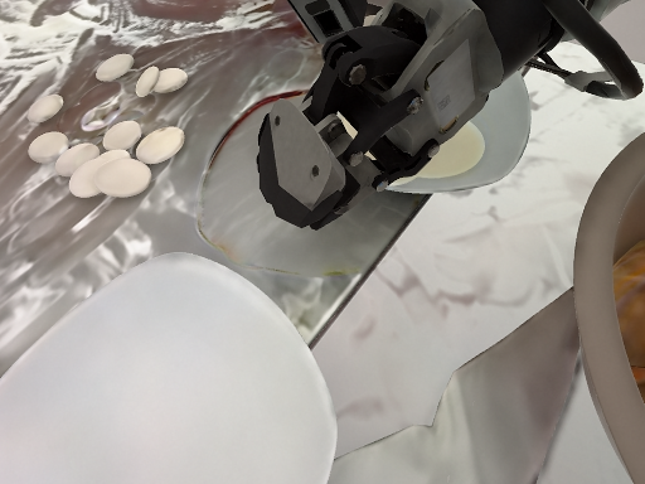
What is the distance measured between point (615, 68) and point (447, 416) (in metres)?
0.17

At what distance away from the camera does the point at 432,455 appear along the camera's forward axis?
163 mm

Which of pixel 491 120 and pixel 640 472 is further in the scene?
pixel 491 120

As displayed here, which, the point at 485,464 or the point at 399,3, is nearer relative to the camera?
the point at 399,3

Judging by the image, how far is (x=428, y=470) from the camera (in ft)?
0.53

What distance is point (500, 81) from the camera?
5.61 inches

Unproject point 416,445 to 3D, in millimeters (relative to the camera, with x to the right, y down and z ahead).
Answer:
(52, 112, 166)

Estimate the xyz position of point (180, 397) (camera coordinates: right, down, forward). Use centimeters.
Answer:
(-8.2, 9.0, 17.5)

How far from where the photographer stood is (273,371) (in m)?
0.17

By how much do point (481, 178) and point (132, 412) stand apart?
27.5 centimetres

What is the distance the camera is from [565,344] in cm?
18.2

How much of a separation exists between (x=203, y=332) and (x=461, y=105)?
0.648 feet

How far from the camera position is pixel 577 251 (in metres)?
0.13

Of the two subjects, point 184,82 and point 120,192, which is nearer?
point 120,192

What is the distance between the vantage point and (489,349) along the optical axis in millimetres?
183

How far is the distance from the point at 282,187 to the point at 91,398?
17.0 centimetres

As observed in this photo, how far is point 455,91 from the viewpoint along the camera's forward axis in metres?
0.14
